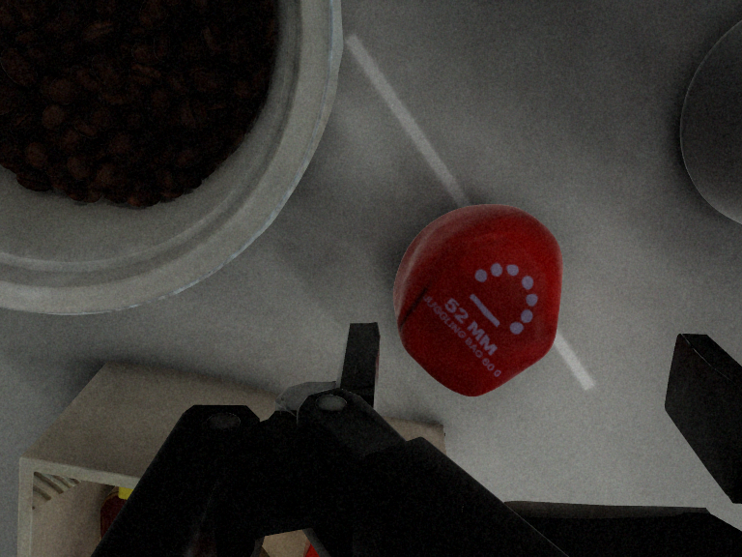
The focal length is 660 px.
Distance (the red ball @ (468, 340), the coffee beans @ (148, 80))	5 inches
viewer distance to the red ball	8 inches
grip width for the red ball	2 inches
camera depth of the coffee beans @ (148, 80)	7 inches
